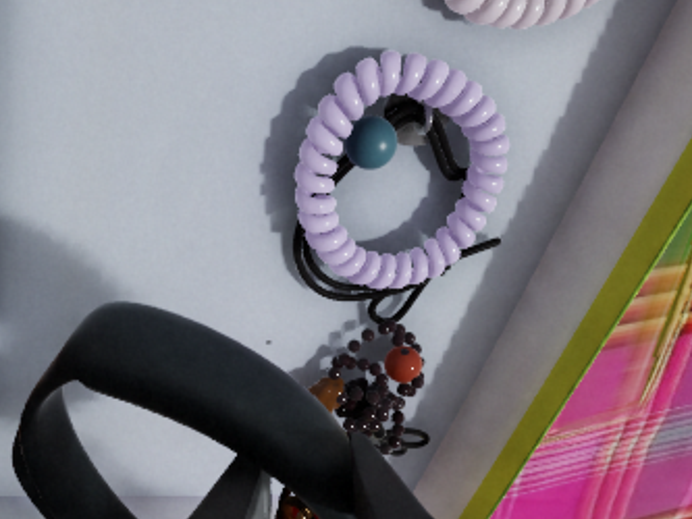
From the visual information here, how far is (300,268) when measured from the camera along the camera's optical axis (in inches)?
5.99

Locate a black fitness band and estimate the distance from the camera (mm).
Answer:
(267, 403), 89 mm

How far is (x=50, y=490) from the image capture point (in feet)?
0.303

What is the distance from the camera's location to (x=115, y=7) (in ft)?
0.377

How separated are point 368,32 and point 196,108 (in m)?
0.042

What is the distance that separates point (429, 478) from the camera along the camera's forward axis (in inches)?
8.50

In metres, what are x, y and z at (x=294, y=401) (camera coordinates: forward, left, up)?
(0.095, 0.009, -0.023)

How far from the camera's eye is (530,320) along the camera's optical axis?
0.184 m

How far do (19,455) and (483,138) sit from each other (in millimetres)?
115

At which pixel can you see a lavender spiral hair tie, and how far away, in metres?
[476, 111], 0.137 metres

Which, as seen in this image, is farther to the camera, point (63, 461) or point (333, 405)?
point (333, 405)

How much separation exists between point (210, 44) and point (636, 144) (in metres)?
0.110

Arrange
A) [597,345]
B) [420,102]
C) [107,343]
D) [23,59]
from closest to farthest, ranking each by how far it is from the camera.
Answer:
[107,343] < [23,59] < [420,102] < [597,345]

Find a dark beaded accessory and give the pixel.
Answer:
[366,420]

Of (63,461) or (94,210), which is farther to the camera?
(94,210)

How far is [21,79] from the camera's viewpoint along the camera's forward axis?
11.5cm

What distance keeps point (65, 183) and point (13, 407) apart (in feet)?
0.221

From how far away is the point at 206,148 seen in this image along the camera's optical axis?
13.4 cm

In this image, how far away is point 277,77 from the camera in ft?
0.432

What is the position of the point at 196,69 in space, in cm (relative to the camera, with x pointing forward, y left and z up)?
(12.5, 3.2, 4.0)
